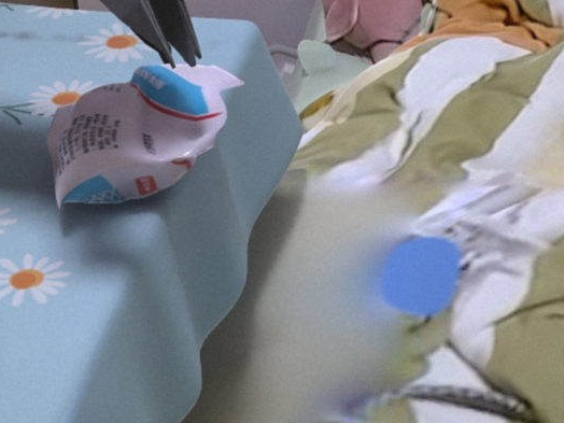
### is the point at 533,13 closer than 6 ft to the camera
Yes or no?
yes

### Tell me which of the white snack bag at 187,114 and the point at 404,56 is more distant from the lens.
the point at 404,56

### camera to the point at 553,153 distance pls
about 3.9 ft

